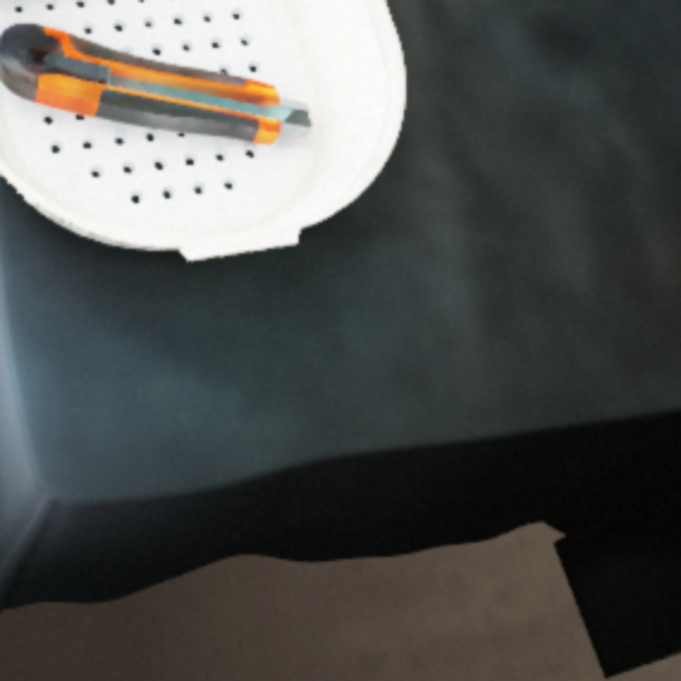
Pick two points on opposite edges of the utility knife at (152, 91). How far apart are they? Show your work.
Physical size: about 3.4 cm
Endpoints: (143, 128), (160, 62)
Size in pixels = sqrt((160 - 143)^2 + (128 - 62)^2) = 68 px
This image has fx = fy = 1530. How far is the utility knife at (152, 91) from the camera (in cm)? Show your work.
Distance from the camera = focal length * physical size / size in pixels = 1530 * 3.4 / 68 = 76.5 cm
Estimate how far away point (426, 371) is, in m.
0.737
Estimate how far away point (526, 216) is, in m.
0.795
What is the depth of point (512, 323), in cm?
76.3
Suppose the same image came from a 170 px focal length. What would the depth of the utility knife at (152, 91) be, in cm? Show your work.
Distance from the camera = focal length * physical size / size in pixels = 170 * 3.4 / 68 = 8.5 cm
